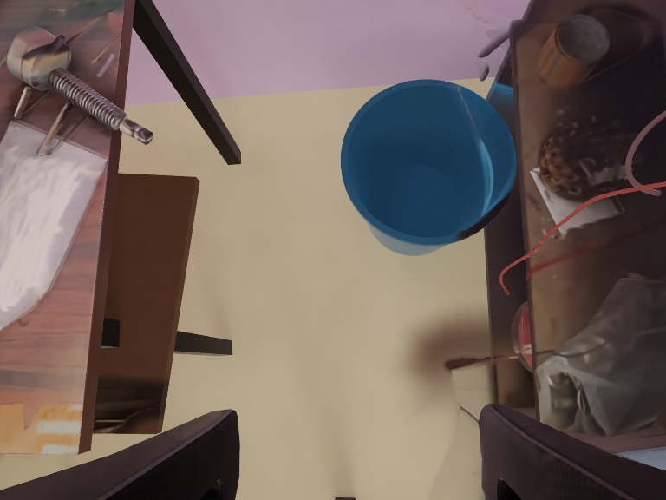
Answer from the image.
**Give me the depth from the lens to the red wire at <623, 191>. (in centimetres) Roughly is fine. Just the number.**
42

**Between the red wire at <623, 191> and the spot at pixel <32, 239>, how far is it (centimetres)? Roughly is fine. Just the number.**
48

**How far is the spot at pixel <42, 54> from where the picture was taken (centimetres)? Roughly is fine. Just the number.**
42

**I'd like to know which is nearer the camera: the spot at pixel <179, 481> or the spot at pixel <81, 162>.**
spot at pixel <179, 481>

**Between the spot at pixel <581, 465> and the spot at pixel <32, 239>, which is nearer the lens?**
spot at pixel <581, 465>

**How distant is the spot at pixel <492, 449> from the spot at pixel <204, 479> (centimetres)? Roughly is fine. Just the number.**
5

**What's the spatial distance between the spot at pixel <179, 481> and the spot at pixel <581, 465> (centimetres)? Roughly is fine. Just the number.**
5

